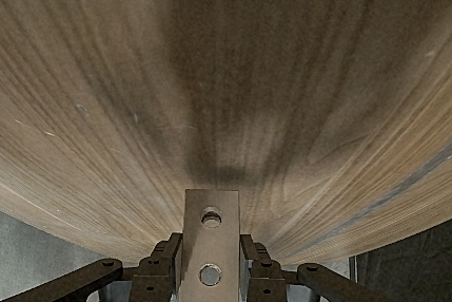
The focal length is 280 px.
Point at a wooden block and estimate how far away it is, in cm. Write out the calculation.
Position in the image: (222, 239)
Endpoints: (182, 246), (240, 248)
Size in pixels = sqrt((240 - 182)^2 + (248 - 246)^2) = 58 px
True size ≈ 2.9 cm
Distance = focal length * true size / size in pixels = 280 * 2.9 / 58 = 14.0 cm
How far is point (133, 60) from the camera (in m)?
0.088
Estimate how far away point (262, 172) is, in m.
0.168
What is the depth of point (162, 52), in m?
0.085
